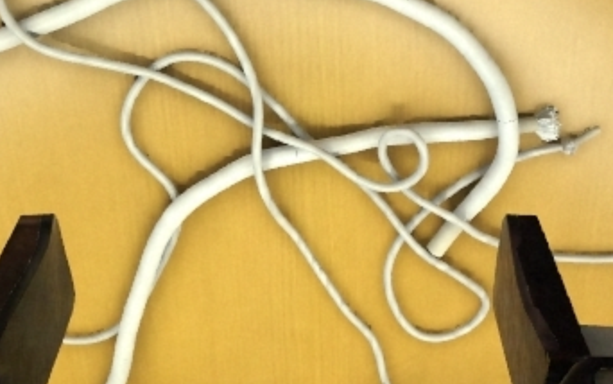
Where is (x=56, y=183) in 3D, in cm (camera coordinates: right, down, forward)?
(-16.9, -0.6, 62.6)

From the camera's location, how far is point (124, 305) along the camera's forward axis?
679mm

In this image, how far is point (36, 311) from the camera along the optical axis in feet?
0.502

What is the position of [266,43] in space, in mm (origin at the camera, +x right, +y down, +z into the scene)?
(-26, -95, 586)

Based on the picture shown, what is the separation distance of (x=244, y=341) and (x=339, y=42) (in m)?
0.247

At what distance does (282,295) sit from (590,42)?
0.283 metres

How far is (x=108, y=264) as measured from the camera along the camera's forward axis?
0.661m

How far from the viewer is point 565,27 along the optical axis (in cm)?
59.4

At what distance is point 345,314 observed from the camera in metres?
0.689

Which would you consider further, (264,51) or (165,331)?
(165,331)

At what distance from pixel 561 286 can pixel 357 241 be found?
51.9 centimetres

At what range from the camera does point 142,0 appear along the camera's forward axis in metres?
0.567

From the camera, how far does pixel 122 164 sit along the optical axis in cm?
62.2

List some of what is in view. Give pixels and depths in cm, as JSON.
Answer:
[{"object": "thin white rope", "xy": [259, 110], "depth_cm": 58.2}]

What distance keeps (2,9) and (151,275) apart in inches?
8.22

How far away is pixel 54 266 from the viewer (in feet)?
0.533
